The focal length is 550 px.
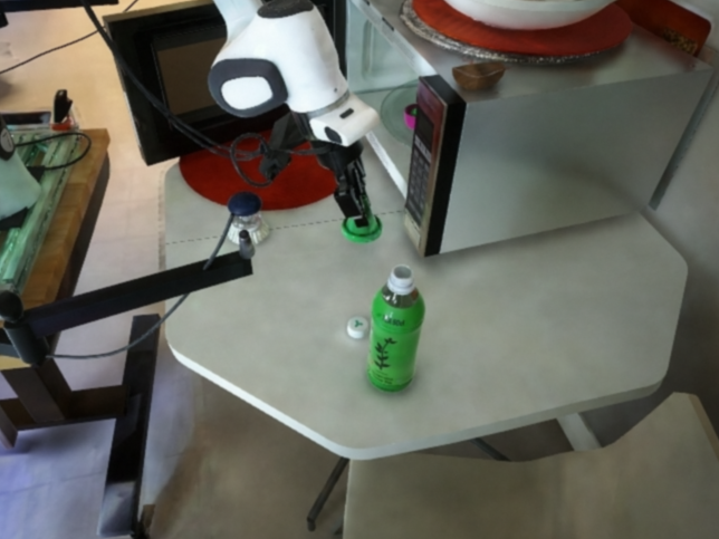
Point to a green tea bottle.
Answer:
(395,367)

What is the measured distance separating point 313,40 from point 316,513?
1023 mm

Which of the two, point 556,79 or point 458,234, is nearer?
point 556,79

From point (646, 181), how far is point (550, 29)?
12.48 inches

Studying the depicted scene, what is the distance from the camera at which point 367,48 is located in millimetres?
1187

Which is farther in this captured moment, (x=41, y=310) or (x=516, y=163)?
(x=516, y=163)

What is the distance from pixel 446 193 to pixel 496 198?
94 mm

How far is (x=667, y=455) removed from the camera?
685 mm

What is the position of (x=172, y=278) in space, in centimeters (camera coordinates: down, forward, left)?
(0.9, 55.4, 18.9)

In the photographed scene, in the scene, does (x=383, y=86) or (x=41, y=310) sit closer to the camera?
(x=41, y=310)

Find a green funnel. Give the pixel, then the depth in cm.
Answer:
(360,234), 91.2 cm

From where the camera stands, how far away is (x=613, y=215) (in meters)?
1.002

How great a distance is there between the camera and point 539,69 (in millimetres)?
803

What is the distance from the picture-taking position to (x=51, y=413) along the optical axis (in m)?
1.321

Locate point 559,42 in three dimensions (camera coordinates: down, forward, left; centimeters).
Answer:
(-35.3, 84.1, -31.2)

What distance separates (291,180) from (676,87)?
0.680 m

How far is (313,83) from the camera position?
0.713 m

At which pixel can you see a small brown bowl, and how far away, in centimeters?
[485, 74], 74.6 centimeters

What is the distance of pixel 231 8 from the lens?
2.508 feet

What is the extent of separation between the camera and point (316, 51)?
691mm
